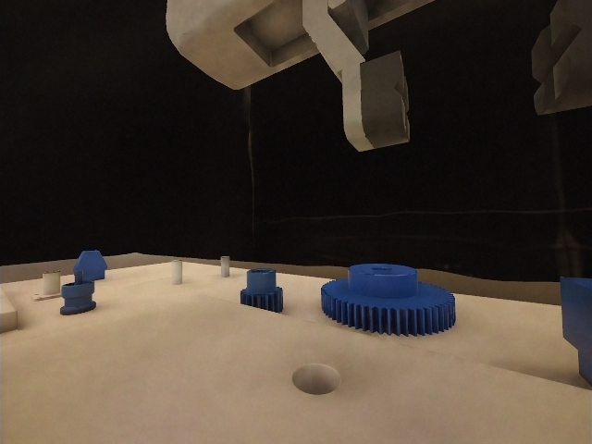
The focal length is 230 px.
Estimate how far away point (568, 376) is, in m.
0.063
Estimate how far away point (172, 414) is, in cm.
3.6
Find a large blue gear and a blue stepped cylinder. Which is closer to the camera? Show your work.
Large blue gear: at (381, 307), depth ≈ 9.2 cm
Blue stepped cylinder: at (75, 295), depth ≈ 12.1 cm
Compare the depths: 9.2 < 12.1
Closer to the camera: large blue gear
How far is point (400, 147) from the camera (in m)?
0.660
